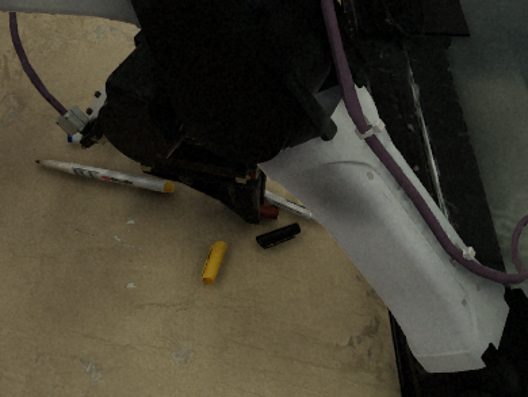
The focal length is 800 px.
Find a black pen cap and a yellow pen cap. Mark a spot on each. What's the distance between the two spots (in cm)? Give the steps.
Black pen cap: at (260, 239), depth ≈ 72.8 cm
Yellow pen cap: at (217, 249), depth ≈ 71.3 cm
Difference in the image plane ≈ 3.8 cm
Depth difference = 72.8 − 71.3 = 1.5 cm
Total distance = √(difference in the image plane² + depth difference²) = √(3.8² + 1.5²) = 4.1 cm
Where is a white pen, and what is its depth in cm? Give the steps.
Pixel: (87, 171)
Edges: (36, 161), (173, 188)
Size in pixels = √((173 − 36)² + (188 − 161)²) = 140 px
Real size ≈ 13.3 cm
Depth = focal length × real size / size in pixels = 800 × 13.3 / 140 = 76.0 cm
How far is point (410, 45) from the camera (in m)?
0.947
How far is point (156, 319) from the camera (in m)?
0.674
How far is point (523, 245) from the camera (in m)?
0.771
